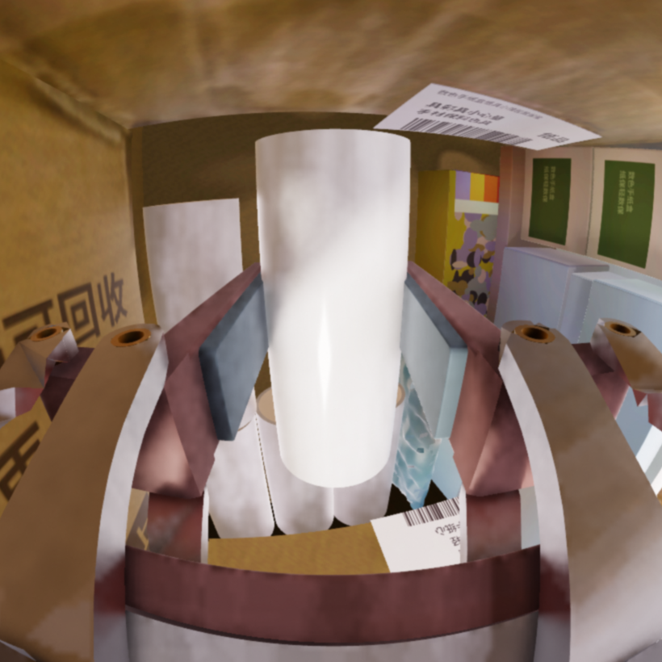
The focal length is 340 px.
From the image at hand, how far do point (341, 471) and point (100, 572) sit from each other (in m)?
0.092

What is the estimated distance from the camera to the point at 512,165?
0.433 ft

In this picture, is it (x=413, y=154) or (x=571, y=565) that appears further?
(x=413, y=154)

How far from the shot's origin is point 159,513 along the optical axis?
0.044m

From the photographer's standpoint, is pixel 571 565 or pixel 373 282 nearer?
pixel 571 565

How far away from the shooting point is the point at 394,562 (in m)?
0.139

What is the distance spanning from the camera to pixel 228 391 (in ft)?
0.187

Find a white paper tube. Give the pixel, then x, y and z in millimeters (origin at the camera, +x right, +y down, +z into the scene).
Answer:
(328, 266), at (-1, -14, 72)

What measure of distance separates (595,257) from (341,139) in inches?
4.59

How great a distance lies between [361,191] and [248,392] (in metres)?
0.049

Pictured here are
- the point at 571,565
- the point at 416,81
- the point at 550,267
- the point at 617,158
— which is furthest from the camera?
the point at 550,267

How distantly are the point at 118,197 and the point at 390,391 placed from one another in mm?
93

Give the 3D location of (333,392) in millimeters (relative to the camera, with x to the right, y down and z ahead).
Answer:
(1, 16, 86)

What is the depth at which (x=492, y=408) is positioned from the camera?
0.136 ft

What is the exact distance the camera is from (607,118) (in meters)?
0.064

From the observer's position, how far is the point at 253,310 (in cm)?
7.6

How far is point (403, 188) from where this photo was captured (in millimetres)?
73

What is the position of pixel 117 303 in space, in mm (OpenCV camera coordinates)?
(-57, -6, 77)
